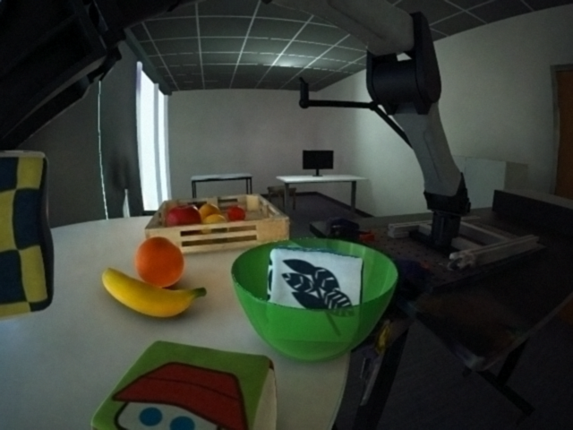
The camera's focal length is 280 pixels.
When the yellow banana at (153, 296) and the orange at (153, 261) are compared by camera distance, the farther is the orange.
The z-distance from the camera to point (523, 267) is 42.0 centimetres.
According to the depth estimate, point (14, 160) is 7.5 centimetres from the camera.
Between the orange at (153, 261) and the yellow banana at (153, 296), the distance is 6.6 centimetres.
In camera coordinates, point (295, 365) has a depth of 23.2 centimetres.
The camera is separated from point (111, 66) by 12.0 centimetres.
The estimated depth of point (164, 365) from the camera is 12.4 centimetres.
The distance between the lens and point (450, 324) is 29.4 centimetres.
